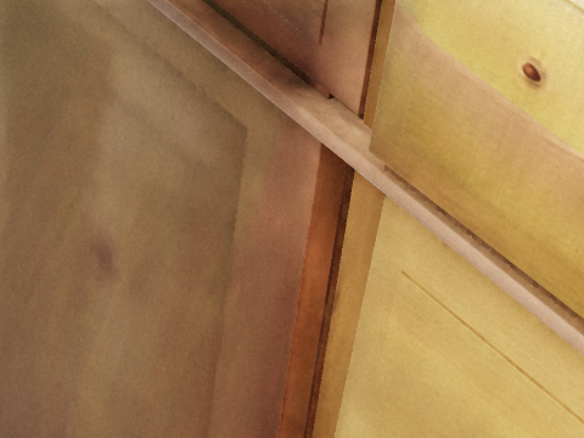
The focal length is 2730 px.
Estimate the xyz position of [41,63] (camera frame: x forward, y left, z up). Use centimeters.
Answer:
(144.4, 13.2, 8.2)

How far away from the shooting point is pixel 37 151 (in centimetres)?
147.5

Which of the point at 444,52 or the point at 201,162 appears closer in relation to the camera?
the point at 444,52

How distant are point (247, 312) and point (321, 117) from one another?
15.2 cm

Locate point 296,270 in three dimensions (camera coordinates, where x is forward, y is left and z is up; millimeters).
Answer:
(1296, -2, -25)

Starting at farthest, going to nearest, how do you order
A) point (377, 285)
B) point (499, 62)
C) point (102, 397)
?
point (102, 397)
point (377, 285)
point (499, 62)

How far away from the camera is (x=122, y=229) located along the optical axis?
142.8 cm

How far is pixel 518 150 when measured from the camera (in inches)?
43.20

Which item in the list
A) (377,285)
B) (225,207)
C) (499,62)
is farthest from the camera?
(225,207)

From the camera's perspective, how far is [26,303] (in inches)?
60.44

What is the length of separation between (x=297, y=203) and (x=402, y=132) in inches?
5.25

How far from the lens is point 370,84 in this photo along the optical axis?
121.2cm

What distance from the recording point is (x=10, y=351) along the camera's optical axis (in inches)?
61.68

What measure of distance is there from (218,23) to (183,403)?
0.24 meters

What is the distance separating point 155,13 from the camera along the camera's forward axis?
1330mm

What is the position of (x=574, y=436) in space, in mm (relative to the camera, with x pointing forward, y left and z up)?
(1146, -119, -91)

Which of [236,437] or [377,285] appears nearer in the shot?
[377,285]

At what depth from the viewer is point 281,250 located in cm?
130.1

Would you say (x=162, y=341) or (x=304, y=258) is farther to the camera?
(x=162, y=341)

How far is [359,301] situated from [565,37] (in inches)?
9.74

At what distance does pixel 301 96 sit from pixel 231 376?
193mm

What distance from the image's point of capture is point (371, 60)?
1.21 metres

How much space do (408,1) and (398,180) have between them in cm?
9.2
